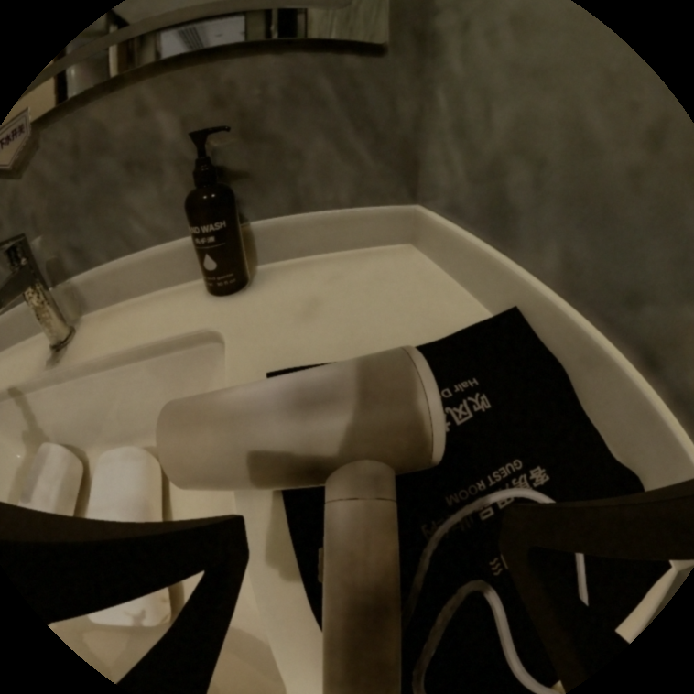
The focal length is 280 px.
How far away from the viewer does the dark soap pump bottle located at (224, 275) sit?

295 mm.

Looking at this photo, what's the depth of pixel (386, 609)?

79 mm.

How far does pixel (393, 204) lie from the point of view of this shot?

382 mm.

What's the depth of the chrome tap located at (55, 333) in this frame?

237 mm.

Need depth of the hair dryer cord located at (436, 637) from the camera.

73 mm.

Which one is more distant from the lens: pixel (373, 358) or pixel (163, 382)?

Pixel (163, 382).

